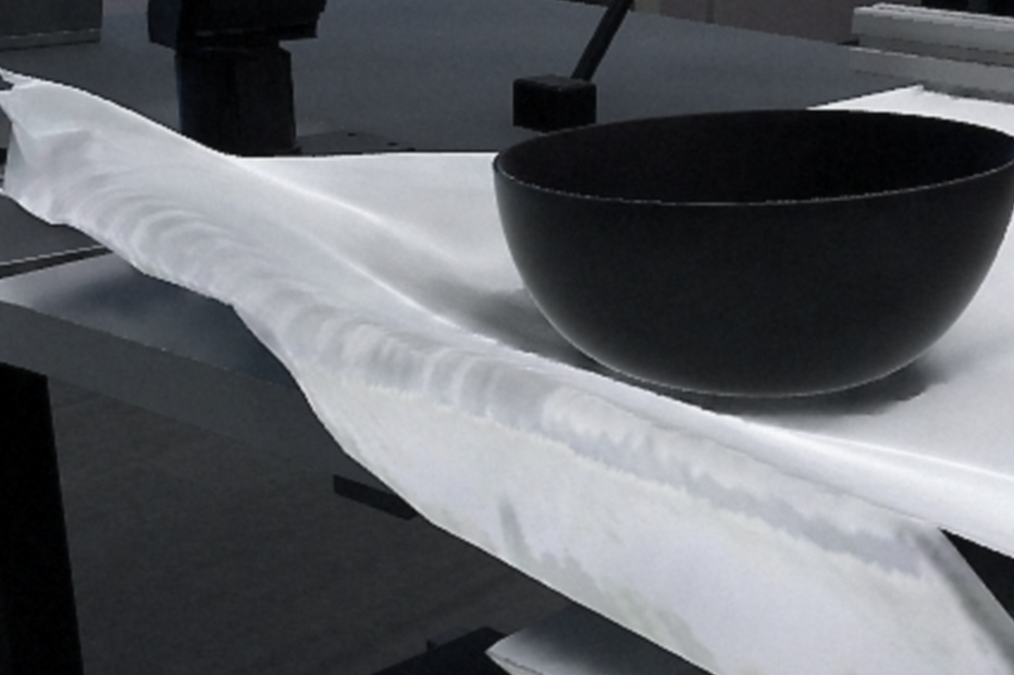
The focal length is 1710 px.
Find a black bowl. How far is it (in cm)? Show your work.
Position in the image: (640, 225)
Endpoints: (511, 252), (997, 252)
Span in pixels = 997 - 511 = 486 px
Actual span ≈ 14.7 cm
Distance = focal length × actual span / span in pixels = 1710 × 14.7 / 486 = 51.7 cm
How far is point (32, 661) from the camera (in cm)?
126.5
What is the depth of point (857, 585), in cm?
37.6
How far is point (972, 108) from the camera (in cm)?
101.6
